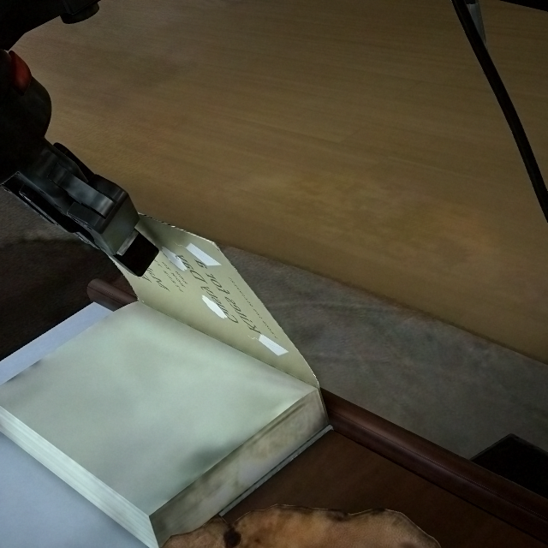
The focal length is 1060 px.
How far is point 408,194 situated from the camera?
1.791m

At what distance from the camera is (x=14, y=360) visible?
33.45 inches

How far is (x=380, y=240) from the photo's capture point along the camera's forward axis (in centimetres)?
168.9

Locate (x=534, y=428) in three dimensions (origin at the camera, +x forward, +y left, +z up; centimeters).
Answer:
(123.2, -30.2, -17.9)

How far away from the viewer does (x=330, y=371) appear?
1.418 meters

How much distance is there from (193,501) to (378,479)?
11.1 cm

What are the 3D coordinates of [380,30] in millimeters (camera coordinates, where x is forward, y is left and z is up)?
(2494, -250, 571)

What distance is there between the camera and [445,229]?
166.8 centimetres

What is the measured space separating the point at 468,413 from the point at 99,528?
71.1 cm

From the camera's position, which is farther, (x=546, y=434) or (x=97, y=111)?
(x=97, y=111)

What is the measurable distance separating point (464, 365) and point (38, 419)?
2.499 ft

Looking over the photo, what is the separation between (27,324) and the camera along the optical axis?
171.7cm

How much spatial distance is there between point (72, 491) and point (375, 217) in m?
1.126

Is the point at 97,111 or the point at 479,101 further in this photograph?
the point at 97,111

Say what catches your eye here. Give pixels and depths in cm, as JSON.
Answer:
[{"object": "long black cable", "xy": [523, 151], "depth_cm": 64.9}, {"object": "yellow paperback book", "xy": [216, 381], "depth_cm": 70.0}]

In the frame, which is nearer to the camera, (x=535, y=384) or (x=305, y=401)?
(x=305, y=401)

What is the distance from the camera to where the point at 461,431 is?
1257 millimetres

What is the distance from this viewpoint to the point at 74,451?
674 mm
